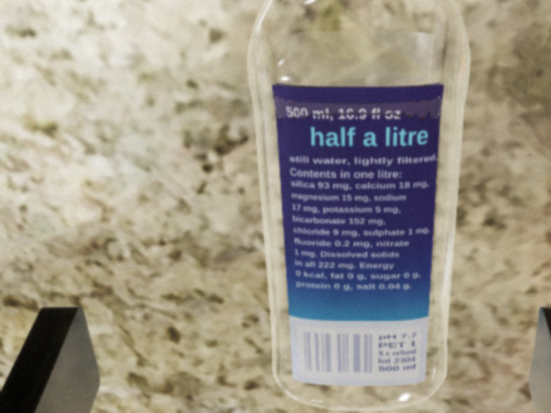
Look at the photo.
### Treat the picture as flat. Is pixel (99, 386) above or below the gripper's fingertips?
below

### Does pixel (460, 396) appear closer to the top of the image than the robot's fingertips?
no

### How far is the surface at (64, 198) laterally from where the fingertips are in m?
0.099 m left

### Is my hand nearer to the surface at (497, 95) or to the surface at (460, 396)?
the surface at (497, 95)

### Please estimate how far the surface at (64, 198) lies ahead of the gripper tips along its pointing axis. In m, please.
0.118 m

